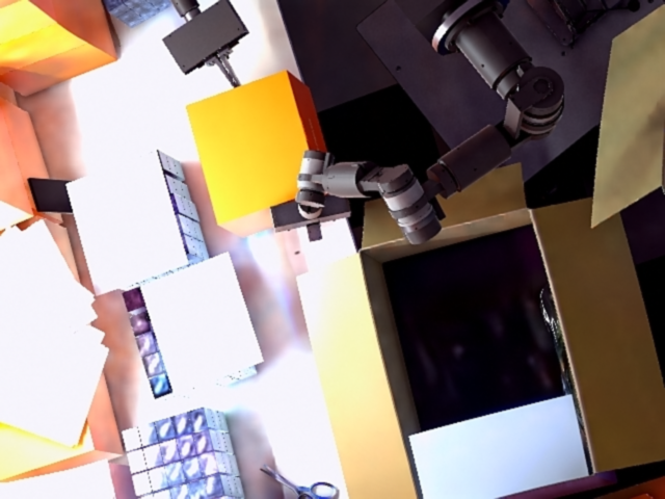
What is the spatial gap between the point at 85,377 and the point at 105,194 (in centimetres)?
39.0

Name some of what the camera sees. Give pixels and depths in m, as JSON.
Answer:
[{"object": "white square sheet", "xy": [212, 320], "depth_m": 4.516}, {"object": "gridded block", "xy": [166, 429], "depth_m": 4.507}]

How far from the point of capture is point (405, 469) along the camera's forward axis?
4.288m

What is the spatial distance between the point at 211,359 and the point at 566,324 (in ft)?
2.440

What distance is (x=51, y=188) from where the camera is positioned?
4697 millimetres

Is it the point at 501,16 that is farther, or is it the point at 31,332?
the point at 31,332

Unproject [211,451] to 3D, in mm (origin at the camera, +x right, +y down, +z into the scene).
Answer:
(-246, 410, 4495)

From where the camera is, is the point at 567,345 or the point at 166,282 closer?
the point at 567,345

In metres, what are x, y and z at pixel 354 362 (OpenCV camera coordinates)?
(0.044, 0.222, 4.365)

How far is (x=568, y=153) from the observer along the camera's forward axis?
4.945 metres

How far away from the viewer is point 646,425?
423.7cm

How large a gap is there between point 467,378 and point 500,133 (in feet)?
1.957

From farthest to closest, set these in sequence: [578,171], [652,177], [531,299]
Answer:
[578,171]
[531,299]
[652,177]

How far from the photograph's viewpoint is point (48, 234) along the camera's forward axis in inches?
179.55

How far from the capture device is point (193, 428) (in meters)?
4.493

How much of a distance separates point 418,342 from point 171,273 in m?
0.527

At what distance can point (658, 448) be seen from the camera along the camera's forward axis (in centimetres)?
423.2

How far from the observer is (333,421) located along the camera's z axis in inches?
173.10
